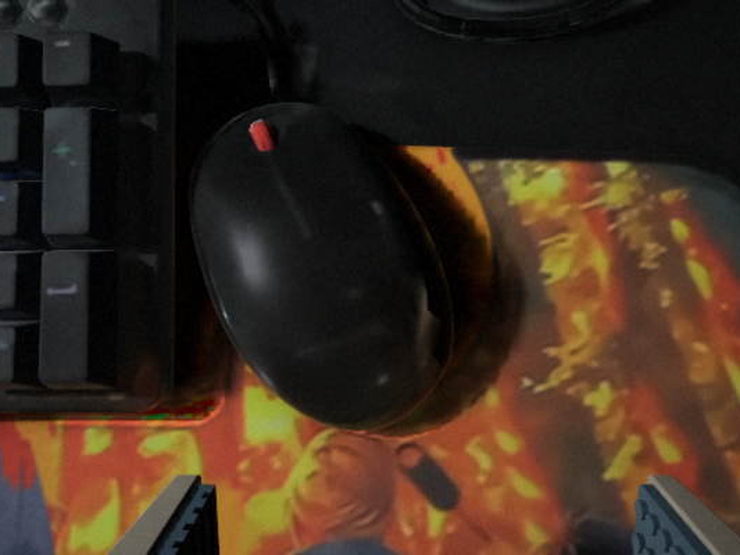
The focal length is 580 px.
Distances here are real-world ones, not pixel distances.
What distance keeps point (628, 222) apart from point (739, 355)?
0.05 m

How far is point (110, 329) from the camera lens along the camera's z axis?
156 millimetres

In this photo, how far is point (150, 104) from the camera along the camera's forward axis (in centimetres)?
16.4

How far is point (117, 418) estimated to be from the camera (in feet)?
0.57

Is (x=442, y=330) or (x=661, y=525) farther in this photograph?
(x=442, y=330)

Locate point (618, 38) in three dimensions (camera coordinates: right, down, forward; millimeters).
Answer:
(86, -83, 197)

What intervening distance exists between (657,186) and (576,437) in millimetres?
83

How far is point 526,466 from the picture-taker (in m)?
0.16

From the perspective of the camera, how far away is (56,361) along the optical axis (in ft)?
0.49

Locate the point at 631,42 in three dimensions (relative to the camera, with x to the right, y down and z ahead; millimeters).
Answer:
(90, -81, 196)

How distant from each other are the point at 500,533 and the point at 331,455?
0.05 metres

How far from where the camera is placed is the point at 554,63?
19.6 cm

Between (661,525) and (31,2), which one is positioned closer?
(661,525)

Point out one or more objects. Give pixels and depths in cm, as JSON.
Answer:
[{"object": "black mouse", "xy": [349, 340], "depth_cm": 14.6}, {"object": "black cable", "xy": [464, 27], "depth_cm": 19.5}, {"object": "mouse cable", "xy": [271, 74], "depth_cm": 19.2}]

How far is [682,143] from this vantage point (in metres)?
0.19

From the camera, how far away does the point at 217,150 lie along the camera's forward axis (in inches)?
6.71

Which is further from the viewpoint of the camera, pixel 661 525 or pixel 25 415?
pixel 25 415

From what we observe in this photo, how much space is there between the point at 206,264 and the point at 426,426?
7.7cm
